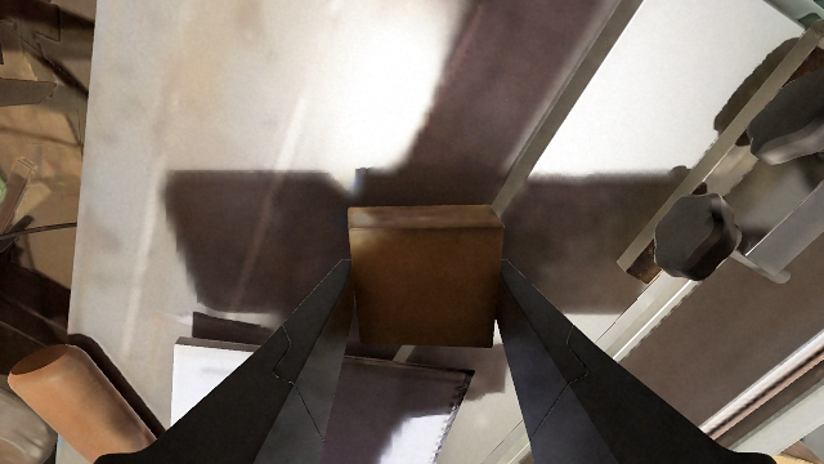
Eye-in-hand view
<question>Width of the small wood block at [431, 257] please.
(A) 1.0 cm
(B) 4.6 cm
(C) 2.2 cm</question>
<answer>B</answer>
